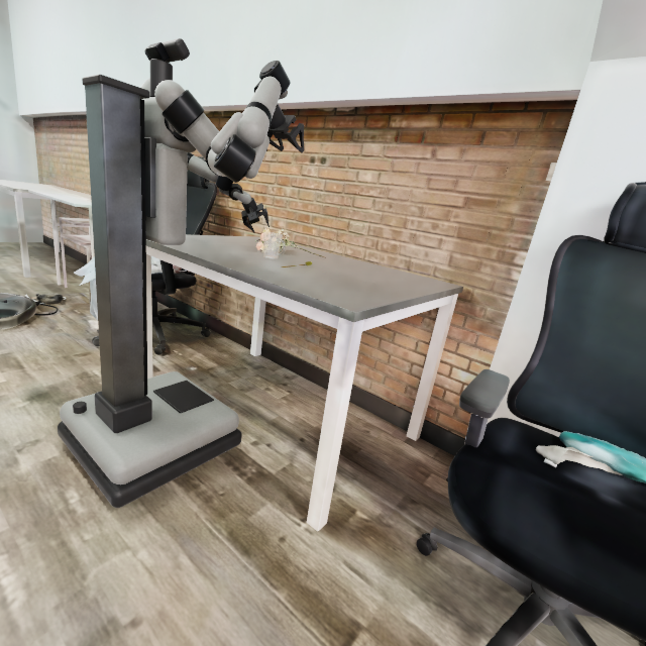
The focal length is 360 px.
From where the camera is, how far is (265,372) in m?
2.157

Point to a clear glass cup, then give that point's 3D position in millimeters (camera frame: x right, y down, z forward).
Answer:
(273,241), at (-198, -322, 1427)

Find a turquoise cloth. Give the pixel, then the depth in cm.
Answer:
(608,451), 91.9 cm

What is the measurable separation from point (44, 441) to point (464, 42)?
2.121 meters

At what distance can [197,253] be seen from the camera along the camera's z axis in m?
1.336

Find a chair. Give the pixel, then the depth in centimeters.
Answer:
(558, 541), 70.2 centimeters

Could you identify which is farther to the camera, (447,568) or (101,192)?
(447,568)

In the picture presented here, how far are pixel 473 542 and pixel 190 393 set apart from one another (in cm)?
117.1

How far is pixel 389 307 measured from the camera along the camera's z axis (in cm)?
102.7

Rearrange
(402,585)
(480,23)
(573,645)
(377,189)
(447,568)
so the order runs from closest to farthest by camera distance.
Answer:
(573,645), (402,585), (447,568), (480,23), (377,189)

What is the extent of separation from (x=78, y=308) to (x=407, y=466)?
2589mm

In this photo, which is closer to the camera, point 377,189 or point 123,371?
point 123,371

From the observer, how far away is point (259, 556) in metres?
1.060

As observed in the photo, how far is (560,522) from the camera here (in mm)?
741

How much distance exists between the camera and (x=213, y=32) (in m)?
2.014

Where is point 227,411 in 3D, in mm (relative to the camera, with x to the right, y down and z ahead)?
(-369, 342, 1394)

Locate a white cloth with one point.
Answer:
(549, 453)

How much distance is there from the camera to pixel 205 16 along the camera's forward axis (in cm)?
203.3

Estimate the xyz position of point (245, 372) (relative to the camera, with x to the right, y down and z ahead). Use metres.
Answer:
(-0.455, 0.294, 2.121)

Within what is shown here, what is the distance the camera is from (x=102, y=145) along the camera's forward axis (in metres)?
0.938

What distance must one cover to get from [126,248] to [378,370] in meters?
1.259
